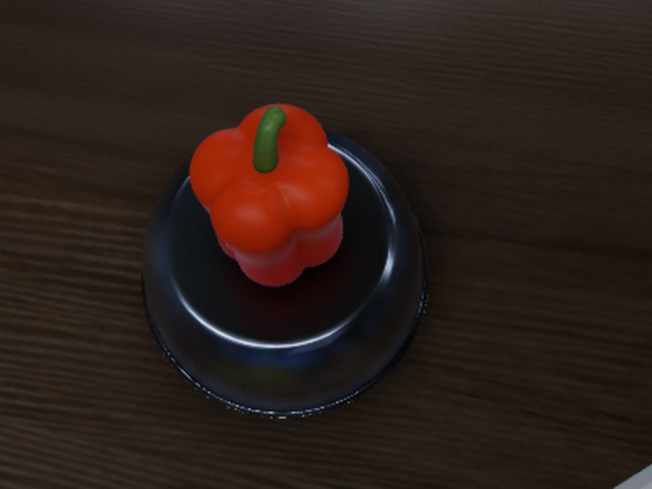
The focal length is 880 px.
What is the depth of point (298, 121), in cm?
27.2
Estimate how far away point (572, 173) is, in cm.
37.6
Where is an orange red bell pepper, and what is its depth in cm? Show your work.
Location: (278, 207)
Edge pixels: (215, 228), (340, 158)
Apparent span = sqrt((340 - 215)^2 + (228 - 158)^2) = 143 px
Physical span: about 4.3 cm
Distance = focal length * physical span / apparent span = 880 * 4.3 / 143 = 26.5 cm
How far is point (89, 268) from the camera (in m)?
0.366
